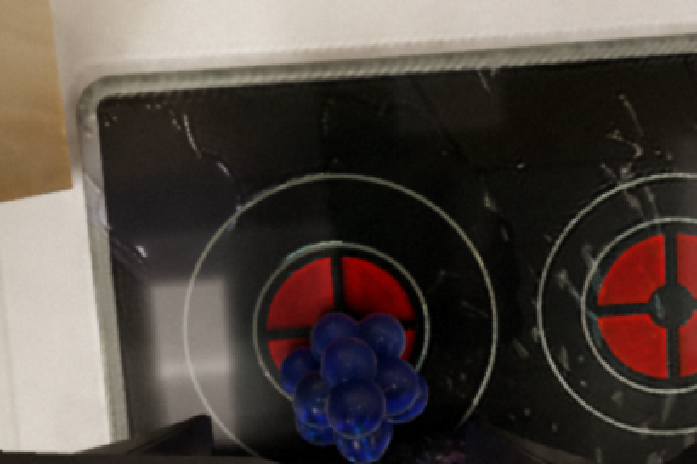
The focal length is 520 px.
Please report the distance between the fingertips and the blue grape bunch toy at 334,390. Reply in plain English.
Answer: Distance from the fingertips to the blue grape bunch toy at 334,390: 0.01 meters.
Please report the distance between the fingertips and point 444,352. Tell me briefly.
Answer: Distance from the fingertips to point 444,352: 0.05 meters.
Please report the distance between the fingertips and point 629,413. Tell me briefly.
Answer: Distance from the fingertips to point 629,413: 0.11 meters.
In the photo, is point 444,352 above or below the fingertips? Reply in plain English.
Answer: In the photo, point 444,352 is above the fingertips.
